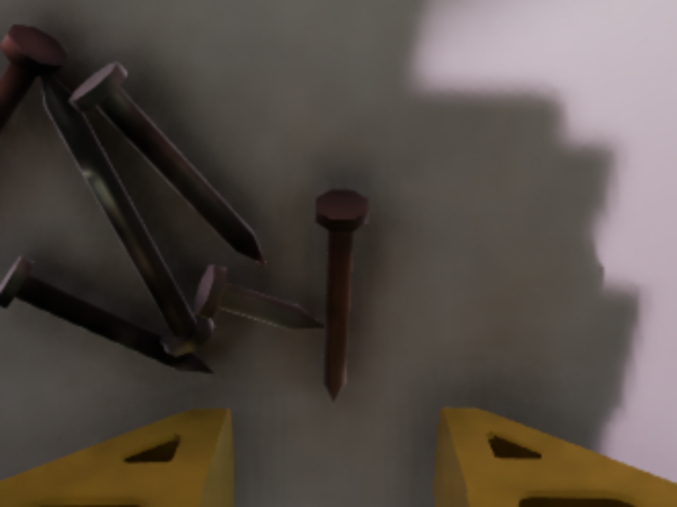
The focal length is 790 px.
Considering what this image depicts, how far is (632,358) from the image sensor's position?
0.10m

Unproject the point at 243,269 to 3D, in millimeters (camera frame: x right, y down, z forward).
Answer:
(-11, 1, 93)

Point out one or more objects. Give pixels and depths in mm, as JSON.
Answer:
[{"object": "loose nail", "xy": [351, 206], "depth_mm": 84}]

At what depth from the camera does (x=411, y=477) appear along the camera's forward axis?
11.1 cm

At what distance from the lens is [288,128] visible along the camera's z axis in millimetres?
83

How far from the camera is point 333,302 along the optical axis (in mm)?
91

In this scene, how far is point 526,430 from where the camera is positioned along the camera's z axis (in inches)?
3.36

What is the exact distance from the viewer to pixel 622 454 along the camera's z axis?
0.11 meters

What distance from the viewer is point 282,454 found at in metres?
0.11

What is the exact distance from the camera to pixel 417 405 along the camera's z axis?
0.10 m

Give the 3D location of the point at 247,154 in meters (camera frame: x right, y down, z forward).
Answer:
(-0.010, -0.011, 0.085)

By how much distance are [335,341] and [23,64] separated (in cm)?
4.5
